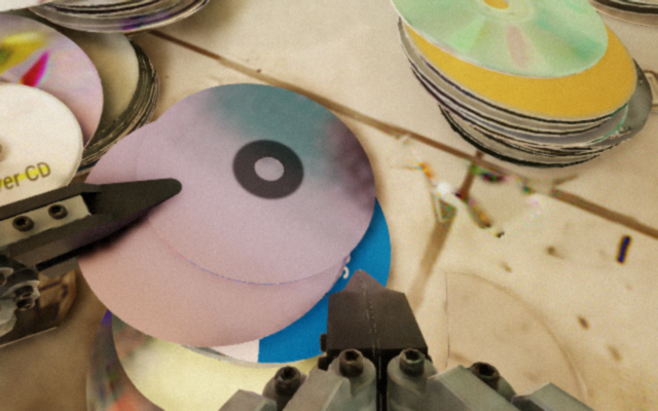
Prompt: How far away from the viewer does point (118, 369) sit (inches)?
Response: 6.2

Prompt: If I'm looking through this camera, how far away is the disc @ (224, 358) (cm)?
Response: 12.6

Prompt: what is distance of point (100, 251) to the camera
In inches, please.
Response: 4.9

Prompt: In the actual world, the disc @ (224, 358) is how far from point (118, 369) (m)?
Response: 0.073

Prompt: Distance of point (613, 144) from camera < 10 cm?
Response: No.

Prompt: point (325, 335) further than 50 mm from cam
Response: Yes.

